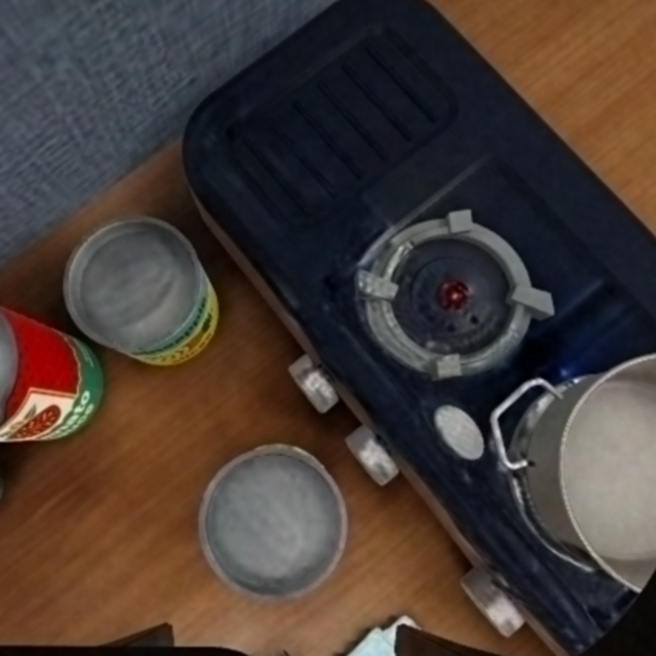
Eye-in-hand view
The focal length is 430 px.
From the viewpoint of this photo, the surface at <26, 435> is 0.18 meters away.
The surface at <26, 435> and the pineapple can at pixel <193, 342> are 0.09 meters apart.
Measured point to point, the surface at <425, 441> and the surface at <231, 544> are 0.10 meters apart.
In this image, the depth of the pineapple can at pixel <193, 342> is roughly 0.22 meters.
The surface at <559, 316> appears at a camera distance of 0.22 meters.
The camera is separated from the surface at <555, 484> by 0.17 meters.
The estimated distance from the surface at <559, 316> to the surface at <555, 484> is 0.09 meters.
